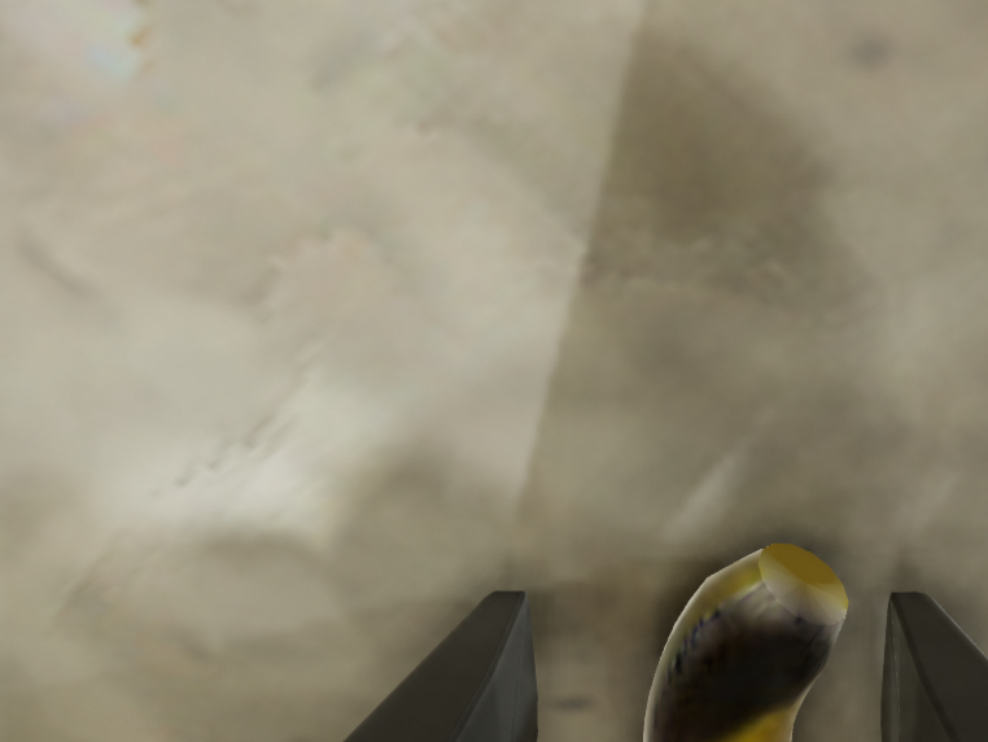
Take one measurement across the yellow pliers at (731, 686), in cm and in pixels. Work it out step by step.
Real size: about 1.2 cm
Opposite edges: (656, 671), (802, 702)
Size in the image = sqrt((802 - 656)^2 + (702 - 671)^2) = 149 px
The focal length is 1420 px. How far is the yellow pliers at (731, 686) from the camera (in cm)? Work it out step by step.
Depth = focal length * real size / size in the image = 1420 * 1.2 / 149 = 11.4 cm
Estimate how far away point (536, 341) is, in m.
0.10
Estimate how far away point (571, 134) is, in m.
0.09
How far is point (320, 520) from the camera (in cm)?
11.2
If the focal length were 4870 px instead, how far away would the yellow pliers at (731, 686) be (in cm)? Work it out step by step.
Depth = focal length * real size / size in the image = 4870 * 1.2 / 149 = 39.2 cm
